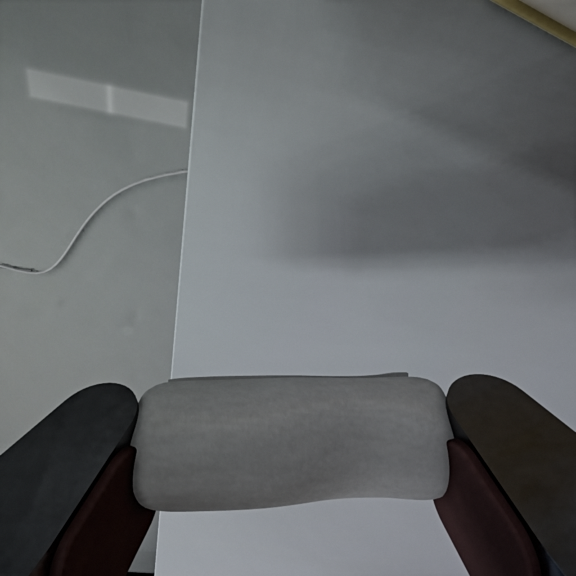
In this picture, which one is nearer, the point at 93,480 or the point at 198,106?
the point at 93,480

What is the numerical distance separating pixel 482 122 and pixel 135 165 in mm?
862

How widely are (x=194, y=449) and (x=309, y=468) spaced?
1.09 inches

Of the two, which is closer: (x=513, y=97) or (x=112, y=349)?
(x=513, y=97)

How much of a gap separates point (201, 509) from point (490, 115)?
157 mm

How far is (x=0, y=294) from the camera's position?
106.4cm

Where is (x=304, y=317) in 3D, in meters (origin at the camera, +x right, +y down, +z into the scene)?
(0.008, 0.014, 0.195)

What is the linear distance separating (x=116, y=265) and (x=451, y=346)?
96.9 centimetres

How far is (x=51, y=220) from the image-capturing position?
94.9cm

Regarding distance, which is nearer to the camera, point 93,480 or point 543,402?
point 93,480

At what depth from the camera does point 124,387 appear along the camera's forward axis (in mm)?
105

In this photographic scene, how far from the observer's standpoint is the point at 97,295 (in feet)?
3.513

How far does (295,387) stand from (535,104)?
5.16 inches

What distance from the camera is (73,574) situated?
0.079 meters

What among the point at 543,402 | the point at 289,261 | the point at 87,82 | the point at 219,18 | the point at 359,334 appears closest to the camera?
the point at 219,18

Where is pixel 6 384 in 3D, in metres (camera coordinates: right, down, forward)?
(-0.879, 0.301, 1.255)

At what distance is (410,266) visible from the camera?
0.590 feet

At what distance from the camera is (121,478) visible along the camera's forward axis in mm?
91

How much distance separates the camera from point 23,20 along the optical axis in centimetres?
72.8

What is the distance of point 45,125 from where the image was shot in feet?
2.720

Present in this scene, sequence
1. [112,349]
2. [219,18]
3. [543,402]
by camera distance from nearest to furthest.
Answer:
[219,18]
[543,402]
[112,349]

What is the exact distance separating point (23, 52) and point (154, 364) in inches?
32.39

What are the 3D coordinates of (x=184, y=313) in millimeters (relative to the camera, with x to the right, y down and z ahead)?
(-49, 12, 192)
